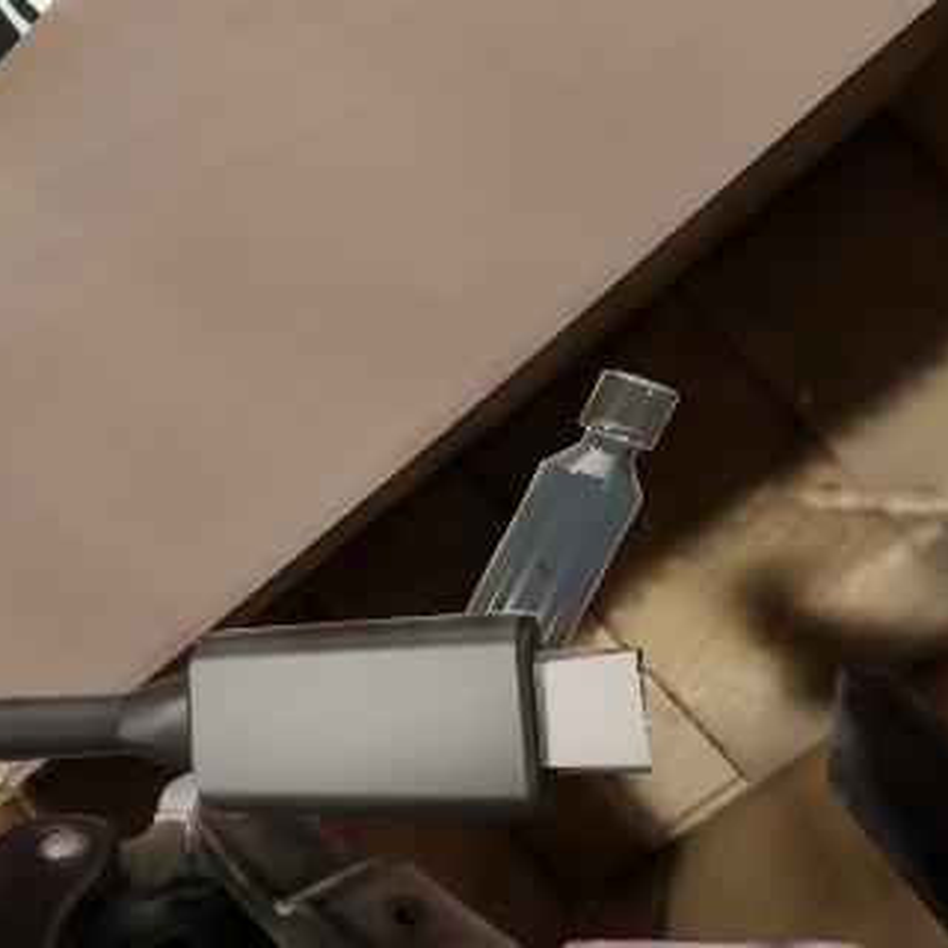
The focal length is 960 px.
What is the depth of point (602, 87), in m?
0.136
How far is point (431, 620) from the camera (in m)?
0.069
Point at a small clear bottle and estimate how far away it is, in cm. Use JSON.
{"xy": [579, 493], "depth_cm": 30.2}
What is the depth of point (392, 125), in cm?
14.1
